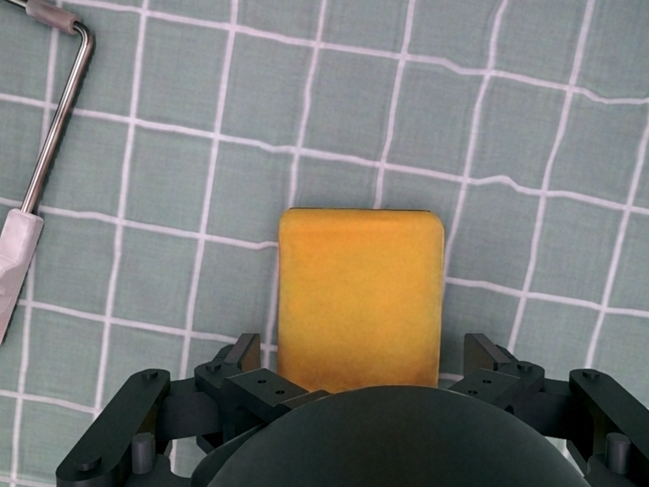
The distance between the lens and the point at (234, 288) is 22.6 cm.
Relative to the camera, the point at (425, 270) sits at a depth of 19.1 cm.
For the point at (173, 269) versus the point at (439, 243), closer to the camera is the point at (439, 243).
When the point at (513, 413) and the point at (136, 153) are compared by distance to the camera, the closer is the point at (513, 413).
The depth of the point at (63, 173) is 22.2 cm.
